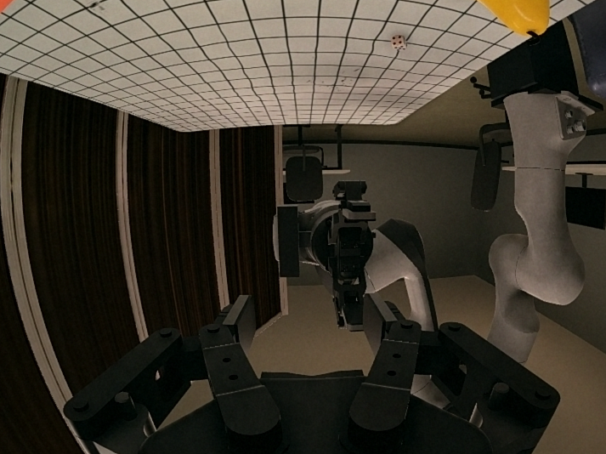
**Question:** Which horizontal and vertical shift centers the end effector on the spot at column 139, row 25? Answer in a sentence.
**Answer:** Relative to where the gripper currently aims, the spot at column 139, row 25 lies 17.8 centimetres to the left and 24.8 centimetres up.

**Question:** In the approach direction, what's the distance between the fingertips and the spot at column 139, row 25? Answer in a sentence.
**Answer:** Counting only the direction the gripper points, the spot at column 139, row 25 is ahead of the jaw tips by 11.0 centimetres.

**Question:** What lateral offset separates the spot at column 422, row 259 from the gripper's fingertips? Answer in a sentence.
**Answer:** The arm's lateral step to align the jaws with the spot at column 422, row 259 is 19.1 centimetres to the right.

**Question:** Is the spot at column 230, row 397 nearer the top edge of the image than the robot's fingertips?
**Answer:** No.

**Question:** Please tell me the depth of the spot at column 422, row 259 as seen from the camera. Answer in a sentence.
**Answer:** The spot at column 422, row 259 lies at roughly 45.1 centimetres from the camera.

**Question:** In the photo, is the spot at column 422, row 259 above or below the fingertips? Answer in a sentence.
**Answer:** The spot at column 422, row 259 appears above the fingertips in the photo.

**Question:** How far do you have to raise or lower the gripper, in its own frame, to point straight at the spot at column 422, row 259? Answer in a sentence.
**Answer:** For the arm to point straight at the spot at column 422, row 259, its up/down shift in the gripper frame is 5.0 centimetres down.

